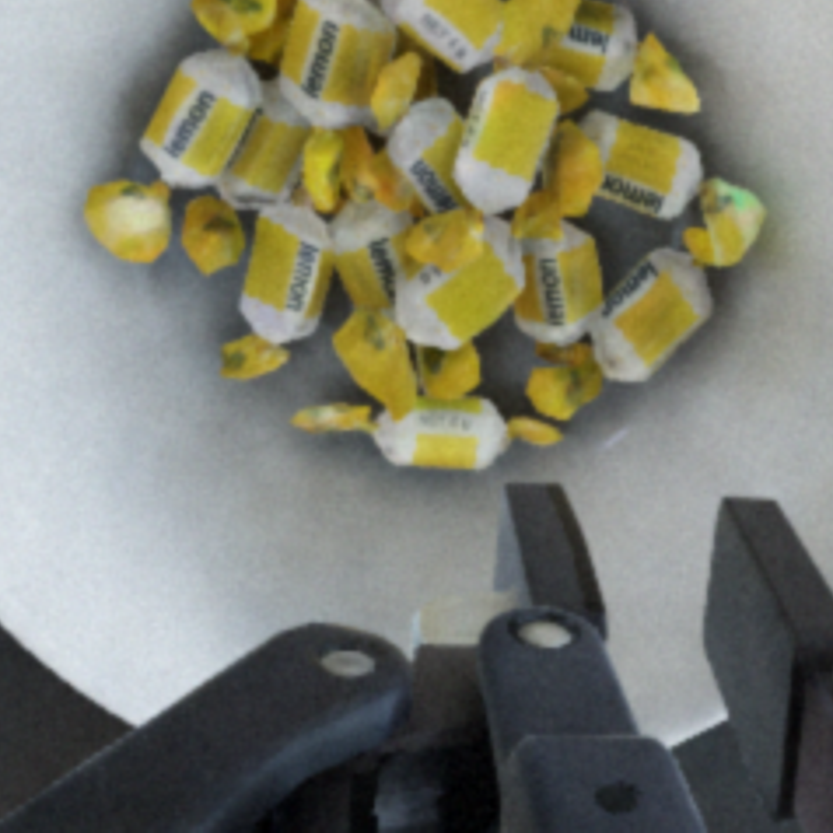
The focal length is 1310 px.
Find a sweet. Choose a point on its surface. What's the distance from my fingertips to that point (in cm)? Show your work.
Where the fingertips would meet: pixel (633, 559), depth ≈ 16.6 cm
Sweet: pixel (526, 99), depth ≈ 22.2 cm
Forward = object depth − fingertip depth = 22.2 − 16.6 = 5.6 cm
Right of the fingertips ≈ -0.9 cm
Down from the fingertips ≈ -6.8 cm
Total distance = √(forward² + right² + down²) = √(5.6² + (-0.9)² + (-6.8)²) = 8.9 cm
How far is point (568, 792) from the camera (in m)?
0.09
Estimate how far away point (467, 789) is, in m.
0.11
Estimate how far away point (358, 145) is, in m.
0.23
